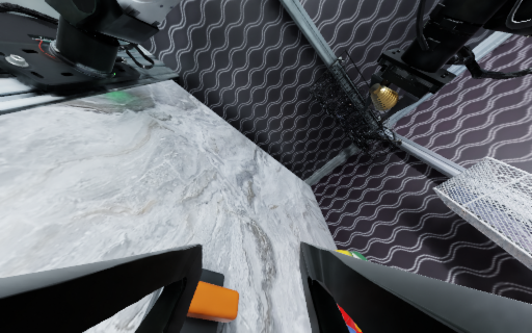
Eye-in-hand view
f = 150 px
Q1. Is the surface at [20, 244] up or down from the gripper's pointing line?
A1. down

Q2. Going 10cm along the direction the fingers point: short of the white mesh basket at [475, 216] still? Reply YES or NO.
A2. YES

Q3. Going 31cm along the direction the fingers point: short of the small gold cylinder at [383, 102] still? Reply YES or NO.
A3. NO

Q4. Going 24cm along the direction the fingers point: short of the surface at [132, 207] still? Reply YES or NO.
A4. NO

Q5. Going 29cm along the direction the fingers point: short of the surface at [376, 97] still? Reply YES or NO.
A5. NO

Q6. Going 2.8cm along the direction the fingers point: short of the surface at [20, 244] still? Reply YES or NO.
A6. YES

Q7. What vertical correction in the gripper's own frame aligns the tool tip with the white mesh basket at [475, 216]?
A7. down: 5.1cm

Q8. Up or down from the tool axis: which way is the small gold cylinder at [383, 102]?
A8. up

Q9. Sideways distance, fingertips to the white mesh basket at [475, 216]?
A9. right: 38.3cm

